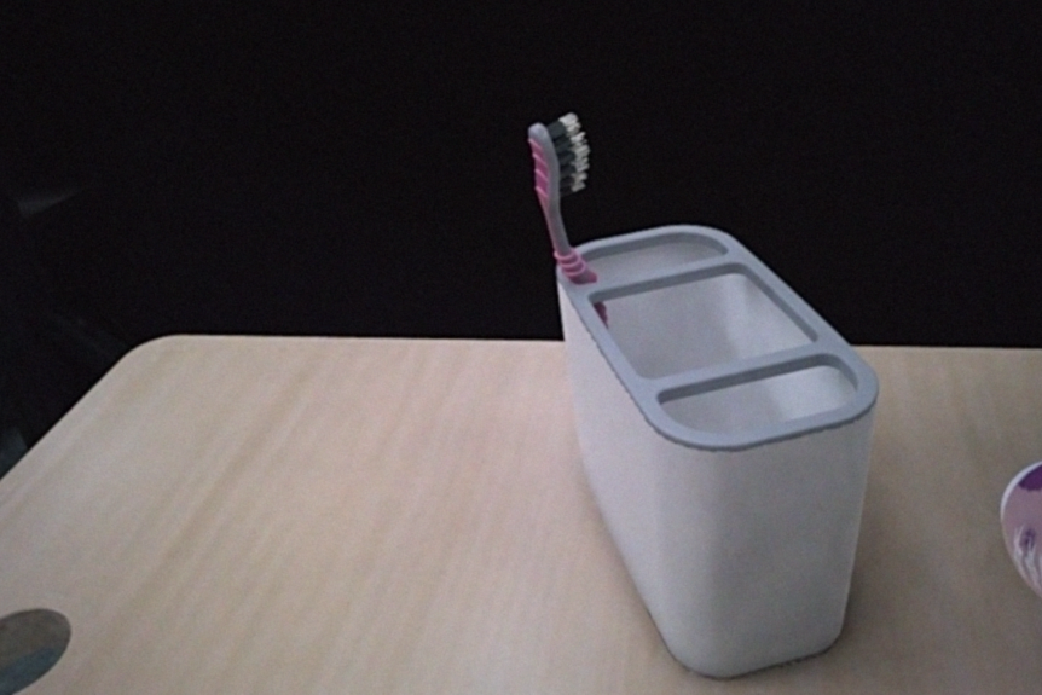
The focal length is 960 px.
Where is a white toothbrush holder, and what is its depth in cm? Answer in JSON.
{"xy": [775, 459], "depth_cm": 29.7}
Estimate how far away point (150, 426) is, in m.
0.534
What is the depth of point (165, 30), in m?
1.530
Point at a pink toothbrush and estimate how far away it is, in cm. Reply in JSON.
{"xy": [553, 150], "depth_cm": 34.5}
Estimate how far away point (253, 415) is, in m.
0.533
